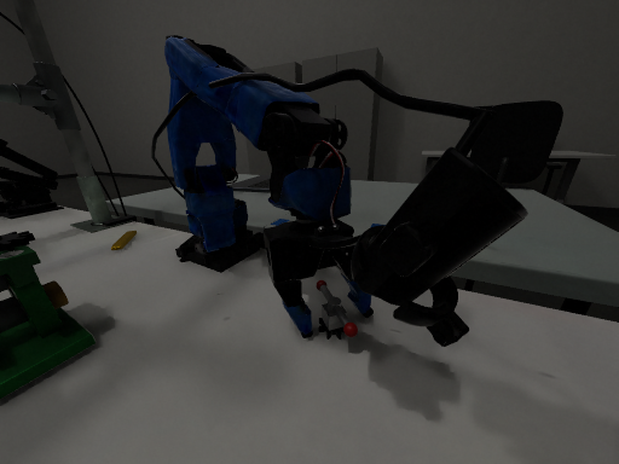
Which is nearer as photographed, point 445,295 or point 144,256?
point 445,295

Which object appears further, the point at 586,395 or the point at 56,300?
the point at 56,300

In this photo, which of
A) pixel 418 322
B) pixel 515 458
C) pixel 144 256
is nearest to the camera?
pixel 418 322

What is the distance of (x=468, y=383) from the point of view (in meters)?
0.166

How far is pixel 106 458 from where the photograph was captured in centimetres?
13.0

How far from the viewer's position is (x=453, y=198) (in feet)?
0.232

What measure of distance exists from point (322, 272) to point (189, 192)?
192mm

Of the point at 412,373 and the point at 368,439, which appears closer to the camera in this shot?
the point at 368,439

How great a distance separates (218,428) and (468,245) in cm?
17.4

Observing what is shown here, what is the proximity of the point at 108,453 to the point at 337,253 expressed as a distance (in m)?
0.181

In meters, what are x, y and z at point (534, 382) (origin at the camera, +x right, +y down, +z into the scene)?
(0.163, 0.109, 0.166)

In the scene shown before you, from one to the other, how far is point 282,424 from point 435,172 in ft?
0.549

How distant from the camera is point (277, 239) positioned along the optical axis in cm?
15.9

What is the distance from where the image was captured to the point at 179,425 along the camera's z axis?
0.475ft

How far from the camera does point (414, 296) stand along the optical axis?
0.331 ft

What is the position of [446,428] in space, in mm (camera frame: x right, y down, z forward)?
(84, 121, 141)

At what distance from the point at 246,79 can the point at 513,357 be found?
289 millimetres

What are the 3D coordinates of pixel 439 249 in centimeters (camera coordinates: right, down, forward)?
(4.6, 0.6, 8.1)

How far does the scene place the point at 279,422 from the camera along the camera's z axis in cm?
14.6

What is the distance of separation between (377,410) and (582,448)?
0.112 metres

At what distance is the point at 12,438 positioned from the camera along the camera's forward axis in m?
0.141

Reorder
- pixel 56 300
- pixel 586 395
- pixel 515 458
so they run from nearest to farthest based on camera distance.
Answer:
1. pixel 515 458
2. pixel 586 395
3. pixel 56 300

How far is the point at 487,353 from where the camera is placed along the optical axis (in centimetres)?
18.9
